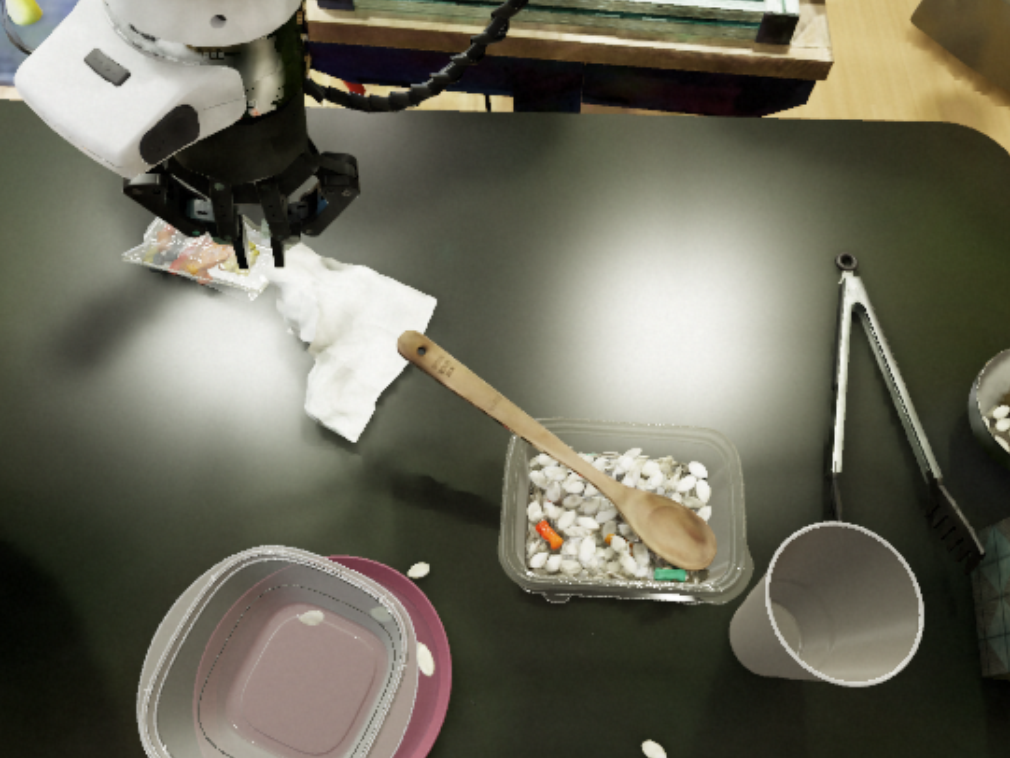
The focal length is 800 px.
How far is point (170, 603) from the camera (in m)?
0.624
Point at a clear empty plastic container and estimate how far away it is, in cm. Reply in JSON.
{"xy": [301, 609], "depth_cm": 62.1}
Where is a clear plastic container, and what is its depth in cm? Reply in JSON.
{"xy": [654, 439], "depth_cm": 65.0}
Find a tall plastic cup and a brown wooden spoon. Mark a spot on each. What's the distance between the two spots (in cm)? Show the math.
Tall plastic cup: at (794, 615), depth ≈ 64.8 cm
Brown wooden spoon: at (658, 523), depth ≈ 63.6 cm
Gap in the image plane ≈ 13.6 cm
Depth gap = 64.8 − 63.6 = 1.2 cm
Distance = √(gap in the image plane² + depth gap²) = √(13.6² + 1.2²) = 13.7 cm
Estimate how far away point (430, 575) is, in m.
0.647
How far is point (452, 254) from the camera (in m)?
0.781
